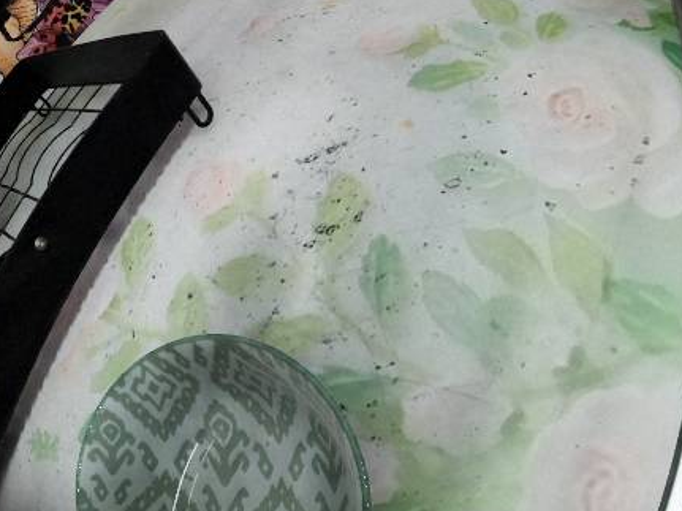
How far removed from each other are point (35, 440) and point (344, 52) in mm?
338

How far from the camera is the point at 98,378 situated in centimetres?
23.0

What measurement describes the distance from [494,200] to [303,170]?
4.31 inches

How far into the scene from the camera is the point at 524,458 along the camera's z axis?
154 mm

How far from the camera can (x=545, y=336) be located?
0.17m

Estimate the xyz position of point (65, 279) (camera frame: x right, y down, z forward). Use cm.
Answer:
(-16.1, 1.5, 22.8)

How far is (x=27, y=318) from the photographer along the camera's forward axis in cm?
21.0

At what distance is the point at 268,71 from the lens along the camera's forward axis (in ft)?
1.03

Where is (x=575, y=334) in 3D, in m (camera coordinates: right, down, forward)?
(0.099, 0.034, 0.169)

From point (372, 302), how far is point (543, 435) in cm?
9.6

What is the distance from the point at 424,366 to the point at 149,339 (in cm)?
15.0

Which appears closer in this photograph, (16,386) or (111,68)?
(16,386)

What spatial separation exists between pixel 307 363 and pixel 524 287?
10.3 cm

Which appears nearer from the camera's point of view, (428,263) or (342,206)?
(428,263)

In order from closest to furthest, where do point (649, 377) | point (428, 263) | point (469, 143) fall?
point (649, 377) → point (428, 263) → point (469, 143)

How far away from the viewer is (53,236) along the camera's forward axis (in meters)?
0.21

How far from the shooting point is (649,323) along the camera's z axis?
16.0 cm

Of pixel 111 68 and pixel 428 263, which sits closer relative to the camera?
pixel 428 263

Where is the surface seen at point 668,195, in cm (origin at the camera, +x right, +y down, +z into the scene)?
(16.4, -2.9, 18.1)

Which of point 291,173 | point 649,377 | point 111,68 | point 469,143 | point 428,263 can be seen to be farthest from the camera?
point 111,68

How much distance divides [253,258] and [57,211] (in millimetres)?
116

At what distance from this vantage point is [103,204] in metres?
0.24

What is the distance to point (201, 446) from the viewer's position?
6.96 inches
